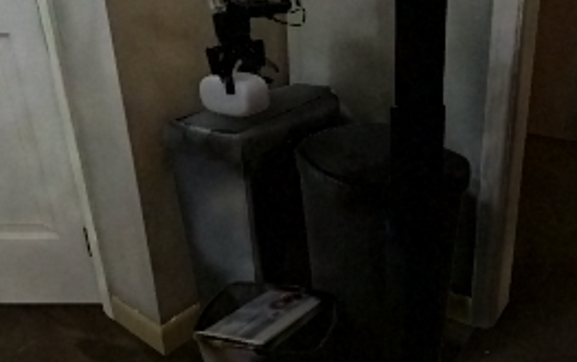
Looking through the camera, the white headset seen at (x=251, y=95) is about 1.00 m away.
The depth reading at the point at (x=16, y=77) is 1.29 m.
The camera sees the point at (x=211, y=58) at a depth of 0.97 m.
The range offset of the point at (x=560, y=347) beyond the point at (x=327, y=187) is 0.23 m.
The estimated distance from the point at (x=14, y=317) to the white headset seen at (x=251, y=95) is 1.05 m.
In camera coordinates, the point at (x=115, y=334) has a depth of 1.42 m.
